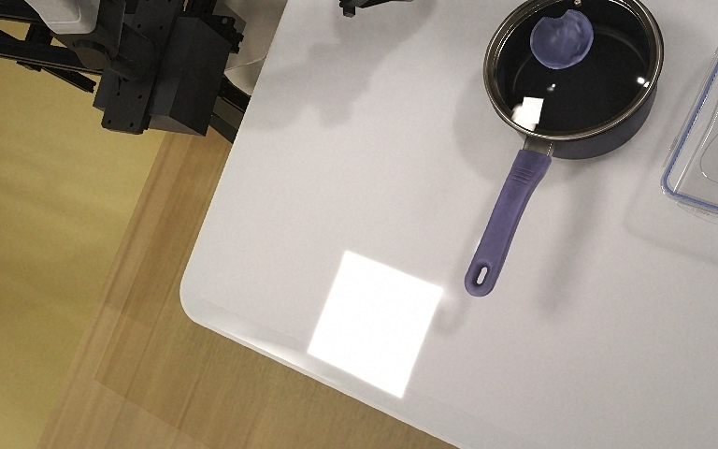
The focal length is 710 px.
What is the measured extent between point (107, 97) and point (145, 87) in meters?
0.072

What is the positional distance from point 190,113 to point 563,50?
1.700ft

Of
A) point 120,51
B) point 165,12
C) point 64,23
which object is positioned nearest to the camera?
point 64,23

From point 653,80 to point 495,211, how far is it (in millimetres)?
187

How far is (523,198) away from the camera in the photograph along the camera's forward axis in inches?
26.66

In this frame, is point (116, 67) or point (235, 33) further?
point (235, 33)

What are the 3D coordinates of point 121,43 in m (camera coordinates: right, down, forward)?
(-0.301, -0.229, 0.899)

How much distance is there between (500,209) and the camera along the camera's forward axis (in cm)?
68.1

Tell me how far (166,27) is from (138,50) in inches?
2.39

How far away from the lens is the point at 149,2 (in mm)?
982

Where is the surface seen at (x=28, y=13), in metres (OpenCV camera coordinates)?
(-0.576, -0.368, 1.239)

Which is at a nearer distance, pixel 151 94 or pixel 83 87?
pixel 151 94

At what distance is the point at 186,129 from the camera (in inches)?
38.88

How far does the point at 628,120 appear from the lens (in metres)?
0.684

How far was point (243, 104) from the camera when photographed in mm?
1486

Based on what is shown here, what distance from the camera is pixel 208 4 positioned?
114.0 cm

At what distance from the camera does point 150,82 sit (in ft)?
3.109
